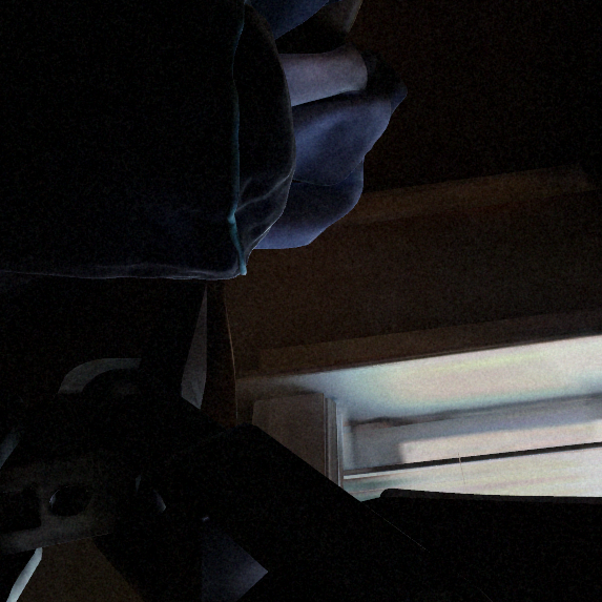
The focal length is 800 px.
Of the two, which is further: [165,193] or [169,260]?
[169,260]

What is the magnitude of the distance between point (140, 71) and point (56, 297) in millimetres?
228

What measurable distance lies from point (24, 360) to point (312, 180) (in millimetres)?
235

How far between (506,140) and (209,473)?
4.157 ft

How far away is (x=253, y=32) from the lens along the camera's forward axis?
0.401m

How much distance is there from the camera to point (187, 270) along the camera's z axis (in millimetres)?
428

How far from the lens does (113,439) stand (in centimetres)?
10.5

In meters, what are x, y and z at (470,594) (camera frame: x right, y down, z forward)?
(0.016, 0.028, 0.075)

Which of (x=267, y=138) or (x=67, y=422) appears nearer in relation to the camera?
(x=67, y=422)

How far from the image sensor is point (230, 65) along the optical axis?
1.280 ft

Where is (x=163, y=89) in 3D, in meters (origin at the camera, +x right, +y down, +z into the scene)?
(-0.062, -0.096, 0.361)

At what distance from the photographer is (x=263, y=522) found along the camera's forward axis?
3.26 inches

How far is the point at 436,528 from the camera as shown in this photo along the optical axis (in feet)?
0.304

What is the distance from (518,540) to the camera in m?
0.091

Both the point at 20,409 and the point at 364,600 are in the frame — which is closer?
the point at 364,600

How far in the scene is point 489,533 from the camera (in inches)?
3.63

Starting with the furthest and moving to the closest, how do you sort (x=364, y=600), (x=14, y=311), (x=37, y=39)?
1. (x=14, y=311)
2. (x=37, y=39)
3. (x=364, y=600)

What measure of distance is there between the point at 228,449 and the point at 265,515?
0.040ft

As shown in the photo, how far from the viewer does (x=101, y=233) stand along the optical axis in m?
0.394

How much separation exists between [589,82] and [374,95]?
784 millimetres

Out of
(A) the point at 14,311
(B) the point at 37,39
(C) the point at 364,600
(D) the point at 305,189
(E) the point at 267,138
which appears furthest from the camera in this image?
(D) the point at 305,189

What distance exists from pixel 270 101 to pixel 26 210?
0.131 metres

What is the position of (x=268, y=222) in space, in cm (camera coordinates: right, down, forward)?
(-1.8, -4.3, 43.4)
